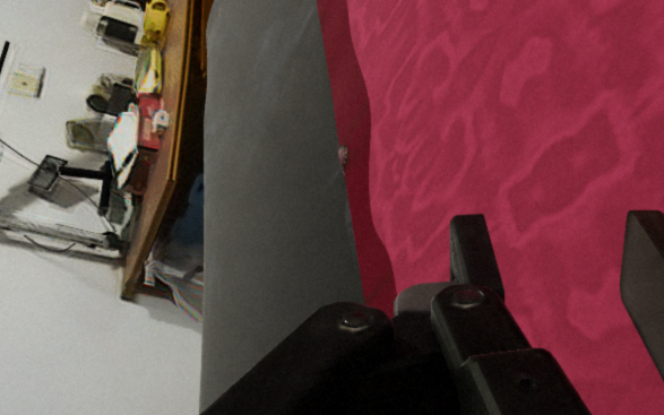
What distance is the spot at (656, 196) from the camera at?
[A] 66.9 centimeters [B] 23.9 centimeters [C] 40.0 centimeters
[B]

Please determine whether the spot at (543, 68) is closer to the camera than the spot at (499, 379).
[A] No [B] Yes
[A]

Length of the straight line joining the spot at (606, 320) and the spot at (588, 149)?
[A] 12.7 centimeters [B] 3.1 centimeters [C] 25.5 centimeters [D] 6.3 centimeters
[D]

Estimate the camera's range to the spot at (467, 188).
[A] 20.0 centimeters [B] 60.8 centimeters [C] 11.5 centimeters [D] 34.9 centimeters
[D]

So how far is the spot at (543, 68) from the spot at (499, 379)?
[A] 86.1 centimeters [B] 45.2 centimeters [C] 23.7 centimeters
[C]

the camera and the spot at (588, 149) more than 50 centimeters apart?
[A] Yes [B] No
[B]

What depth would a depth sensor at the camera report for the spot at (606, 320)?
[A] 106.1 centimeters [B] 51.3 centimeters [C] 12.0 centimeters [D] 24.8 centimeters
[D]

